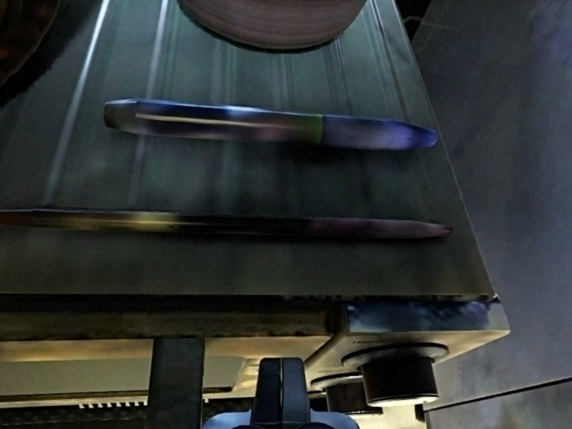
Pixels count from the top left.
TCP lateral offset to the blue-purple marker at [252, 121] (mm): 12 to the left
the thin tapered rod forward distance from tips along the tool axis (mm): 20
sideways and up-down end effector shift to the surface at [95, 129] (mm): 76 to the left, 87 up
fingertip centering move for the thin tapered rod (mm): 5 to the right, 51 up
